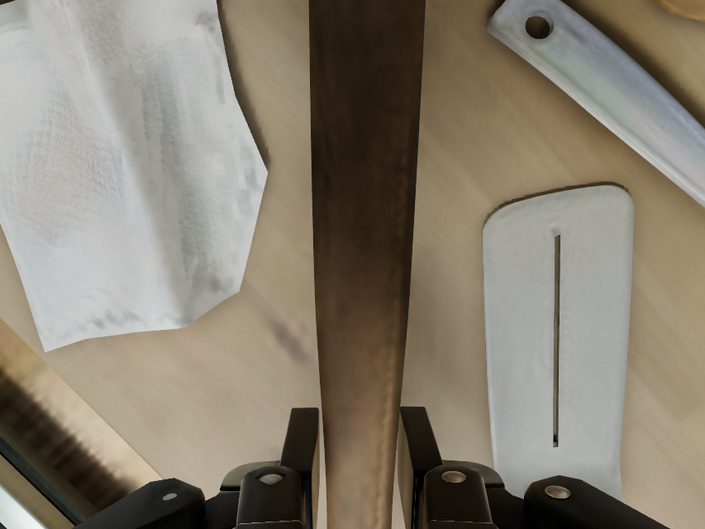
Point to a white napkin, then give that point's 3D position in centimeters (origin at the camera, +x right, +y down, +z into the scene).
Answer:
(159, 140), at (-7.7, -5.0, 26.8)

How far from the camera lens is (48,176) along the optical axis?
0.888 feet

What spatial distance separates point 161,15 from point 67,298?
121mm

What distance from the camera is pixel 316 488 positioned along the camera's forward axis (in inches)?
6.13

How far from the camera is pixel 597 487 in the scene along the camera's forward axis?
0.306m

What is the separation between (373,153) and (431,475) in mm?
70

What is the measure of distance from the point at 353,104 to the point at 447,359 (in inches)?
6.87

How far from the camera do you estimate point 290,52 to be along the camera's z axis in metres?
0.277

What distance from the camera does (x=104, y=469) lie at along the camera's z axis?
36.3 cm

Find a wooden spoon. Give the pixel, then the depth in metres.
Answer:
(354, 37), 0.150 metres

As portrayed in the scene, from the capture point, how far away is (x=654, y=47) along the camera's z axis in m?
0.282

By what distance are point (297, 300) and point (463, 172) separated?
90 mm

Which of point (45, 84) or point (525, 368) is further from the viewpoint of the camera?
point (525, 368)

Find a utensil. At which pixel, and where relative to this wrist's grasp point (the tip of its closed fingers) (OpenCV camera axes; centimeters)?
(690, 157), offset (13.3, -8.9, 9.4)

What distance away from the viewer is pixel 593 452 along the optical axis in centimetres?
30.7

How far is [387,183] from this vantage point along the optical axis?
154 millimetres

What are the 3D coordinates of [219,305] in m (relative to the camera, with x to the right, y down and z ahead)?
(-0.058, 0.018, 0.294)

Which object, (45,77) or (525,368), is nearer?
(45,77)

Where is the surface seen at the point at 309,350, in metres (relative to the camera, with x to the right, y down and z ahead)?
(-0.019, 0.038, 0.299)

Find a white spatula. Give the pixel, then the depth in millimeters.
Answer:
(590, 454), 307 millimeters

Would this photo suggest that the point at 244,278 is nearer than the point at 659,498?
Yes
